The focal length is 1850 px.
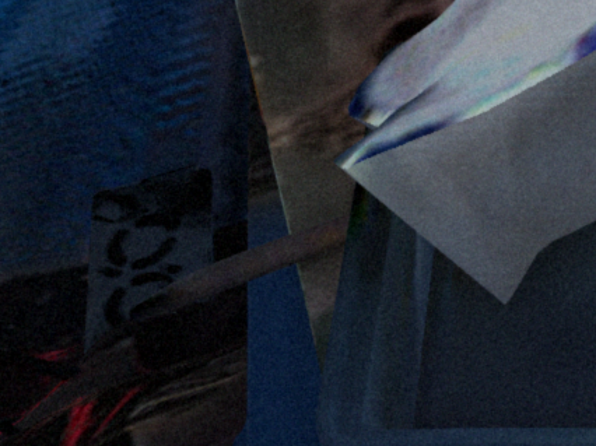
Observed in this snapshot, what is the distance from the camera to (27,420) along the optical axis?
0.852 metres

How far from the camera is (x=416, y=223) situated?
267 millimetres

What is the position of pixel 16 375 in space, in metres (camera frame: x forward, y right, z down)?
(0.921, -0.140, 0.076)

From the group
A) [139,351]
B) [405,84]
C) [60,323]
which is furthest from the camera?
[60,323]

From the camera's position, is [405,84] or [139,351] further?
[139,351]

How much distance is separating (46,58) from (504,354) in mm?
686

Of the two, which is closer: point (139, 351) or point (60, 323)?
point (139, 351)

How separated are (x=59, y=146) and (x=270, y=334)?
353 millimetres

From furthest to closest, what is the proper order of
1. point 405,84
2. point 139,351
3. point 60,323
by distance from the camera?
1. point 60,323
2. point 139,351
3. point 405,84

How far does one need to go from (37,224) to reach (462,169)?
781 millimetres

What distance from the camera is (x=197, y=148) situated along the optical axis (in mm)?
989

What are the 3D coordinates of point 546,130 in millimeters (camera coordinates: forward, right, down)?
(264, 35, -13)

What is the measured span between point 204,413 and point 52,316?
0.274 metres

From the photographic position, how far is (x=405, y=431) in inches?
11.07

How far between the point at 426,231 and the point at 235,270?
0.494 feet

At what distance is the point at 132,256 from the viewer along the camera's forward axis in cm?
93.1

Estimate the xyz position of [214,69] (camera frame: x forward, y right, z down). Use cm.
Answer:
(95.6, -4.3, -7.9)

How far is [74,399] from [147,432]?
0.093 metres

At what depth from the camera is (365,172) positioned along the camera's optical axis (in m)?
0.256

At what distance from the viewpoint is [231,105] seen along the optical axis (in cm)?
97.1

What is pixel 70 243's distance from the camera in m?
1.031

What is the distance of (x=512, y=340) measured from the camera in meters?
0.294
